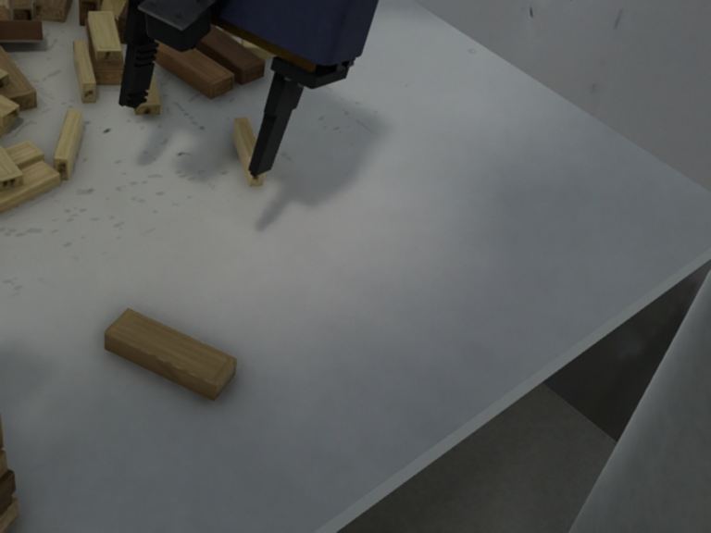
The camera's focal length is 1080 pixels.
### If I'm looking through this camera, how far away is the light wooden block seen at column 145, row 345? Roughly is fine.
approx. 55 cm

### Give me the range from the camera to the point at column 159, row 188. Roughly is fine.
approx. 67 cm

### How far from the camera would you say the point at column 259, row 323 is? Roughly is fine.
approx. 60 cm

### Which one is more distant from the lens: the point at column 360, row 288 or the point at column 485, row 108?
the point at column 485, row 108

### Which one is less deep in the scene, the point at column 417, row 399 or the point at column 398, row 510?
the point at column 417, row 399

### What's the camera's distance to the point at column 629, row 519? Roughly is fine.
approx. 37 cm

